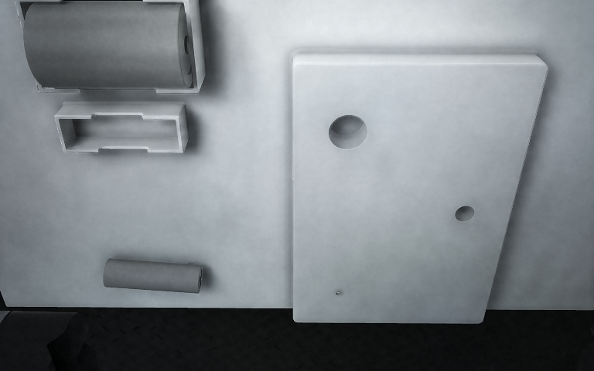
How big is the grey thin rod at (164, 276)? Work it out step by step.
Real size ≈ 5.1 cm
Edge pixels: (103, 272), (201, 279)
Size in the image = √((201 - 103)² + (279 - 272)²) = 98 px
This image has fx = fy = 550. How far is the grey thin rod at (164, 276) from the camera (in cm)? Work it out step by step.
Distance = focal length · real size / size in the image = 550 · 5.1 / 98 = 28.6 cm
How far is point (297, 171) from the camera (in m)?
0.255
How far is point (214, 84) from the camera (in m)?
0.246
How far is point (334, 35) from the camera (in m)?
0.234
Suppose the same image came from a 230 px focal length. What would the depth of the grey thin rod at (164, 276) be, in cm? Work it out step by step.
Distance = focal length · real size / size in the image = 230 · 5.1 / 98 = 12.0 cm
